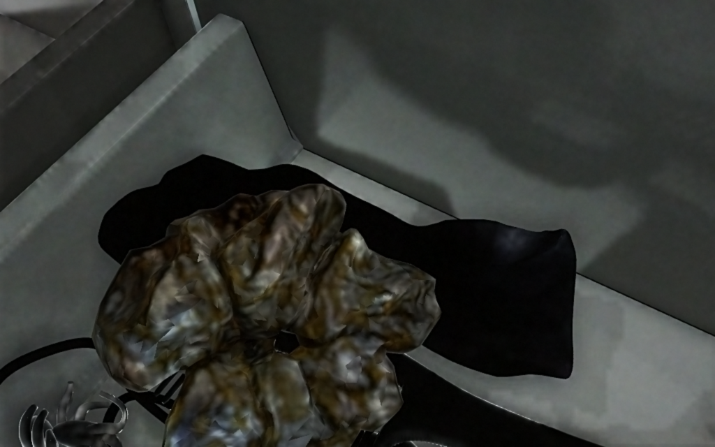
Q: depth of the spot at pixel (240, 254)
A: 213 millimetres
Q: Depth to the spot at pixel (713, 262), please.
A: 233 millimetres
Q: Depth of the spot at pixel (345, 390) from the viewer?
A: 216 millimetres
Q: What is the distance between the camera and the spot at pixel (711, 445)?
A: 238 millimetres
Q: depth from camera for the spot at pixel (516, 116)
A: 233 millimetres
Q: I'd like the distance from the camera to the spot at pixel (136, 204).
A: 252 millimetres
